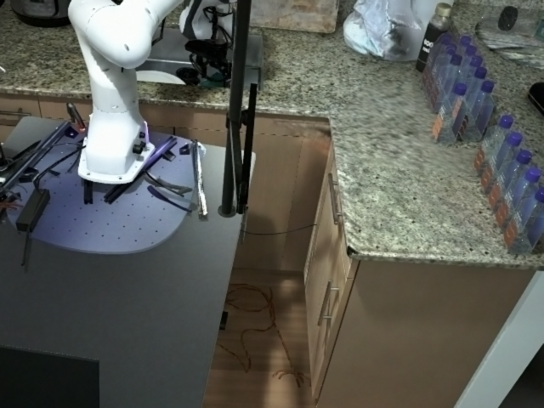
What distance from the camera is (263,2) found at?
7.036 ft

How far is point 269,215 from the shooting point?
215.2 cm

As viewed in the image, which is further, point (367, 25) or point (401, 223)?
point (367, 25)

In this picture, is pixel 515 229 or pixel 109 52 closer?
pixel 109 52

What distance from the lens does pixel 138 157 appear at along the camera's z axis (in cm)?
156.1

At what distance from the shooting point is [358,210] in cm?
153.1

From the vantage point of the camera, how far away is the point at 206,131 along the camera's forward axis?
1.899 metres

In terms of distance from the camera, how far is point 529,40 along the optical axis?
2.074 m

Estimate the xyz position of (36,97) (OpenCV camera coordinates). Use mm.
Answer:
(-704, -318, 1806)

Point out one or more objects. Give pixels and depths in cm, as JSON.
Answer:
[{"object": "cabinet door", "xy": [326, 252], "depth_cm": 187.6}, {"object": "water bottle", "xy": [444, 121], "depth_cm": 172.0}]

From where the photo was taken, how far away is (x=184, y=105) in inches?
71.48

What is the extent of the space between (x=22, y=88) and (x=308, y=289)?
1167 mm

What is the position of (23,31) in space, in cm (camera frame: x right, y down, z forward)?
(-82.4, -57.0, 200.6)

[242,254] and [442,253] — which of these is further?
[242,254]

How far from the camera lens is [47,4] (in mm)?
1952

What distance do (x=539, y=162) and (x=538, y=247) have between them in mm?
226

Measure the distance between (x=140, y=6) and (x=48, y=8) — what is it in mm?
792

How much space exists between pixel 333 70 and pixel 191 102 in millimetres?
520
